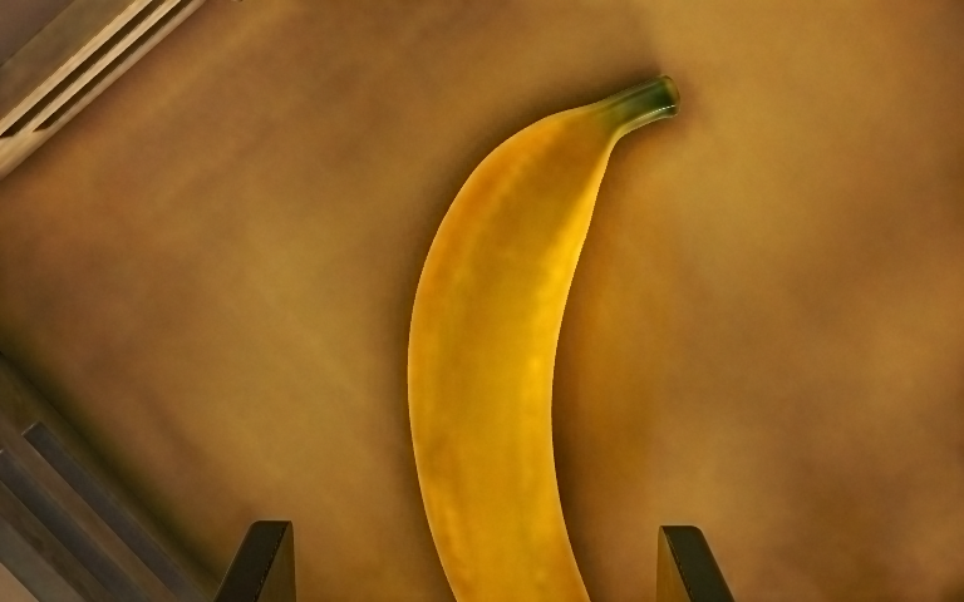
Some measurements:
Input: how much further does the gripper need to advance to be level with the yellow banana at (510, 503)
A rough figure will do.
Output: 7 centimeters
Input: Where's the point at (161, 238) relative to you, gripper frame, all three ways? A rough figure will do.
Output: Left by 8 centimeters; up by 4 centimeters; forward by 11 centimeters
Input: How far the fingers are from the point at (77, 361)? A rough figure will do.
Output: 15 centimeters
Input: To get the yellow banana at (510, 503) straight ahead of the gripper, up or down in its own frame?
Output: Down
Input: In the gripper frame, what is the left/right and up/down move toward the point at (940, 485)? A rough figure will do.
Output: Right by 13 centimeters; down by 3 centimeters
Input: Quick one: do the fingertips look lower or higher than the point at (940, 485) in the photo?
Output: Lower
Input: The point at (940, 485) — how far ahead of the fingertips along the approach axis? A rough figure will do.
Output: 11 centimeters
